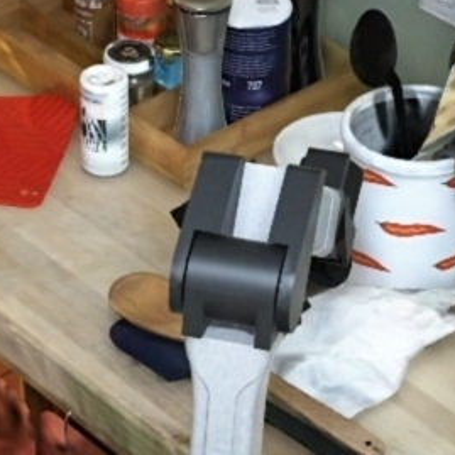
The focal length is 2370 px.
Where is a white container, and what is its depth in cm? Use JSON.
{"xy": [105, 95], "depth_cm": 241.3}
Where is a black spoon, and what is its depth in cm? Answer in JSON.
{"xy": [376, 54], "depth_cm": 234.8}
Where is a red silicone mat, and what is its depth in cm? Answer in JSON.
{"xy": [26, 158], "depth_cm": 249.8}
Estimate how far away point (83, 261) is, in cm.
235.4
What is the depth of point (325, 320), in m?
2.201
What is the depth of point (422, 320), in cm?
218.6
